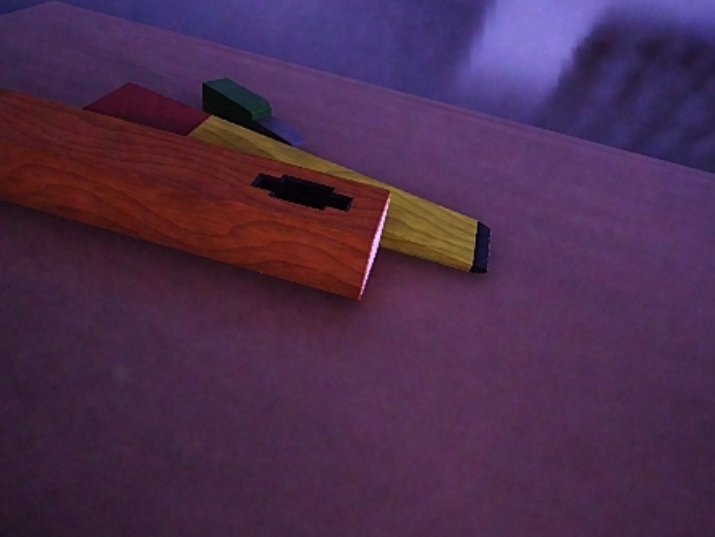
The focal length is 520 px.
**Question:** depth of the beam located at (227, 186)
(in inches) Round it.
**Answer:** ~5 in

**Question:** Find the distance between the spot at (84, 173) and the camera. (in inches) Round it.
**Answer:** ~5 in

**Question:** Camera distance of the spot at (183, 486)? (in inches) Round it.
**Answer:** ~4 in

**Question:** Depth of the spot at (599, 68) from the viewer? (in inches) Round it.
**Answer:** ~58 in

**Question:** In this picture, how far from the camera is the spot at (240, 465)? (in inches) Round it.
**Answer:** ~4 in

